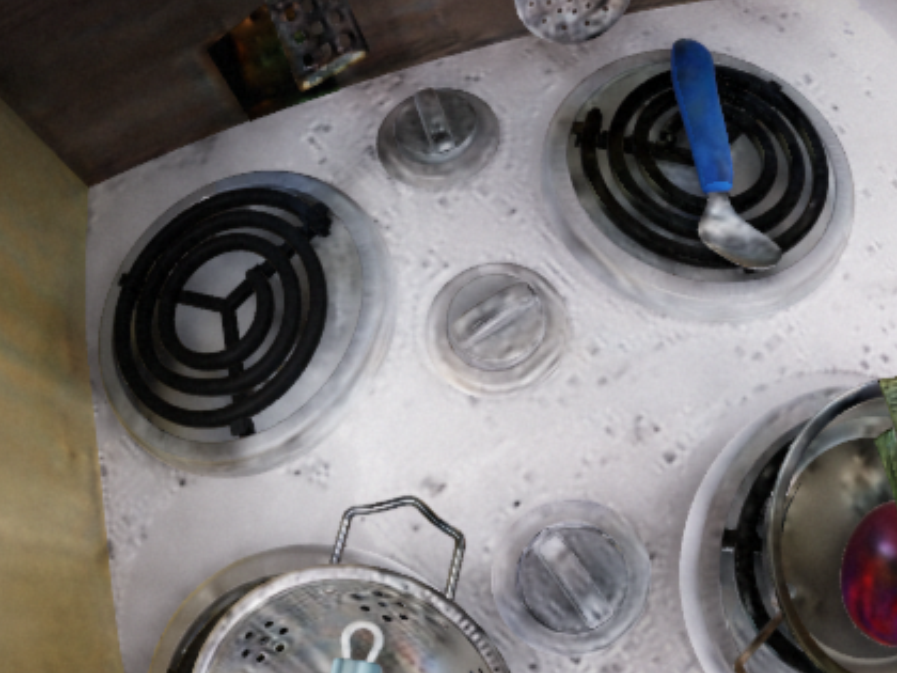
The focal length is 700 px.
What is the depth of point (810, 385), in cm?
24.4
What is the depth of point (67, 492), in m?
0.24
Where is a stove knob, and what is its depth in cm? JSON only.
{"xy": [581, 571], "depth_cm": 21.4}
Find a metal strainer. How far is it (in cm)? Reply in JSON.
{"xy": [545, 30], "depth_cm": 23.0}
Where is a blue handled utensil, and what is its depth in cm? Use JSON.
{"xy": [727, 231], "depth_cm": 24.4}
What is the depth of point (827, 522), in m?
0.21
